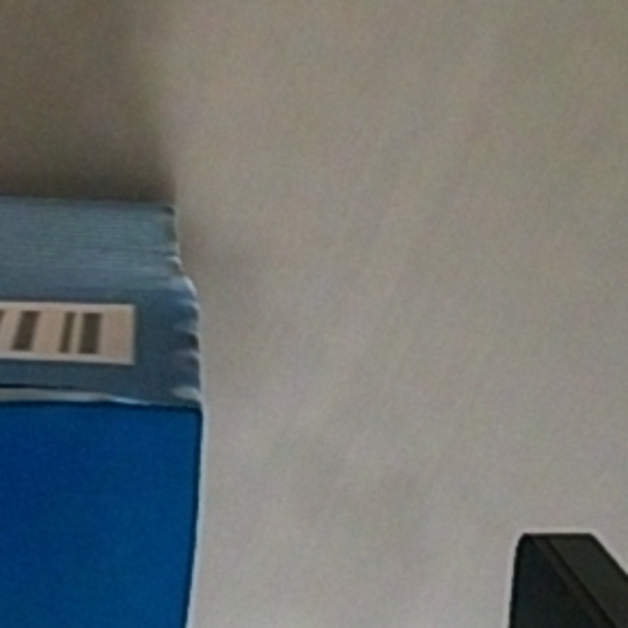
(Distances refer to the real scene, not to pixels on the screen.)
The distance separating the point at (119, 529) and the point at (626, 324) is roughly 17.8cm.
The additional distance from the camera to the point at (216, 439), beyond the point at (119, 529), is 14.4cm.
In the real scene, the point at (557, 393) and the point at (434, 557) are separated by 4.5cm, point to point.
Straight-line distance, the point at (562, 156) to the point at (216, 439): 9.3cm.
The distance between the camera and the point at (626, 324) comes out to 31.5cm.
